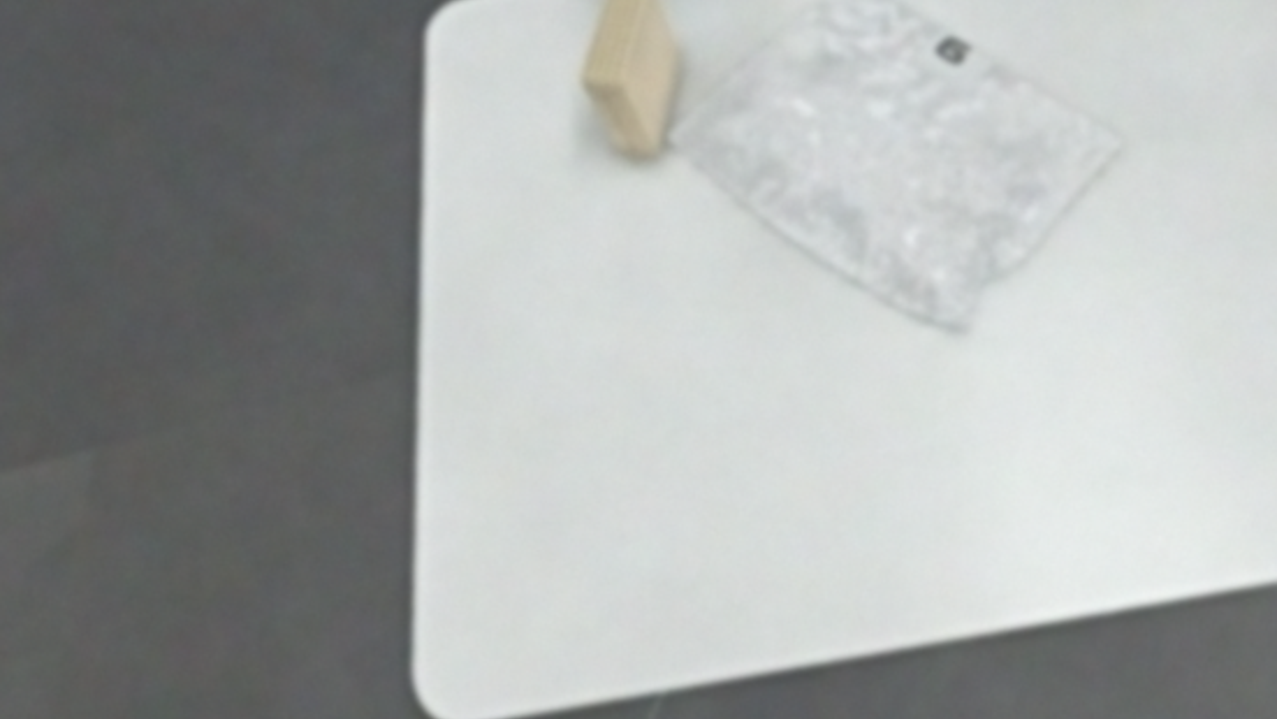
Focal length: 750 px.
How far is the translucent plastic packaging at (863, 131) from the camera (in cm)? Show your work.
Physical size: about 26.9 cm
Edges: (749, 60), (1037, 241)
Size in the image = sqrt((1037 - 749)^2 + (241 - 60)^2) = 340 px
Depth = focal length * physical size / size in the image = 750 * 26.9 / 340 = 59.3 cm
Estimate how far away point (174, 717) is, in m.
1.25
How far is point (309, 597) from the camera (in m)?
1.30
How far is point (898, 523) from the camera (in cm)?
46.2
